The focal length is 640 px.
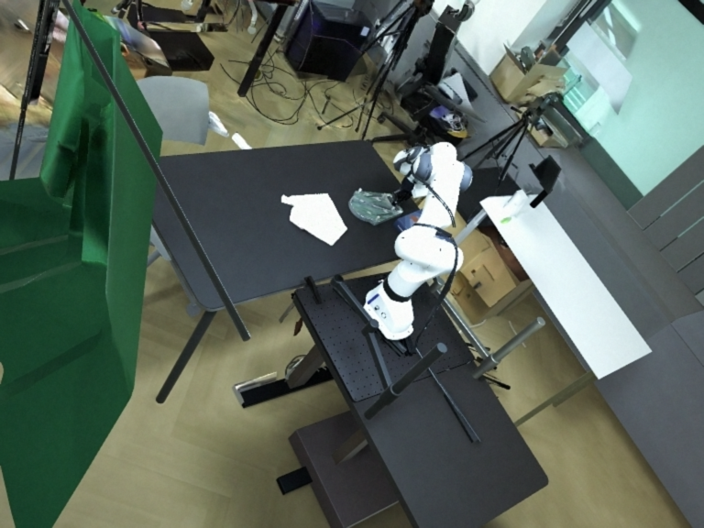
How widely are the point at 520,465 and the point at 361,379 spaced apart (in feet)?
2.25

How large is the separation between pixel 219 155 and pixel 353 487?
4.935 ft

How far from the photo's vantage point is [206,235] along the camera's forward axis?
91.64 inches

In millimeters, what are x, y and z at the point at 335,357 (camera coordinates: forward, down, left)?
(2238, 325, 59)

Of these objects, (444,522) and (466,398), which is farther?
(466,398)

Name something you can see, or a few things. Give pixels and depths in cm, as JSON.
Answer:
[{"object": "white cloth", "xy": [313, 212], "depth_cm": 268.0}, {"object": "flat board", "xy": [376, 212], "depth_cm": 286.0}]

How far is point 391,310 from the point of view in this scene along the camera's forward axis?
2335 mm

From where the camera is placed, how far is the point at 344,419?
2.92 m

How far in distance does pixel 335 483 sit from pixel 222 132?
1602 millimetres

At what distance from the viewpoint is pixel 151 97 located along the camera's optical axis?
2.65 meters

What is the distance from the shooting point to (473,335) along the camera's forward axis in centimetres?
249.1

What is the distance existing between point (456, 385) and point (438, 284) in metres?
0.40

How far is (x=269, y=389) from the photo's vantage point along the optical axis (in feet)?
9.51

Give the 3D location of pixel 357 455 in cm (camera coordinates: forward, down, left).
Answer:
(283.6, 84.6, -2.2)

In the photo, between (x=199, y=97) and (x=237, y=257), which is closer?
(x=237, y=257)

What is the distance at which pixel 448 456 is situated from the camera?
2.22 meters

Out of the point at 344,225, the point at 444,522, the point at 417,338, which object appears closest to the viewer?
the point at 444,522

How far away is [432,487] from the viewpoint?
2.11 meters
